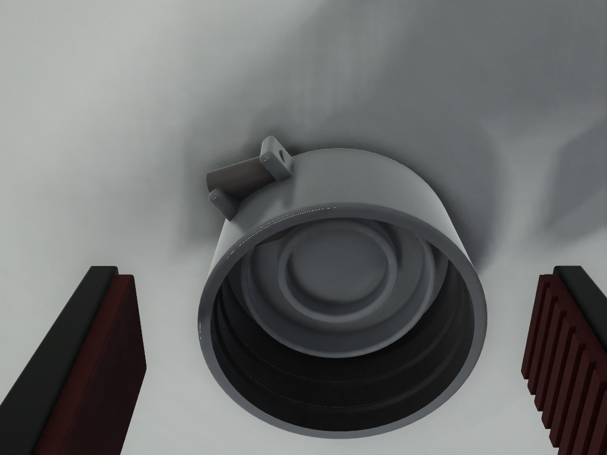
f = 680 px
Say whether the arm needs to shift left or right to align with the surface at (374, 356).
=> right
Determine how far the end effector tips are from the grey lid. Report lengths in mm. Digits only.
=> 33
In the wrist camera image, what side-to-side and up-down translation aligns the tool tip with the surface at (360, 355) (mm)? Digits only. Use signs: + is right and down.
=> 8, 29
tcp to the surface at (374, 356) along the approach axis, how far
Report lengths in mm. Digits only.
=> 19
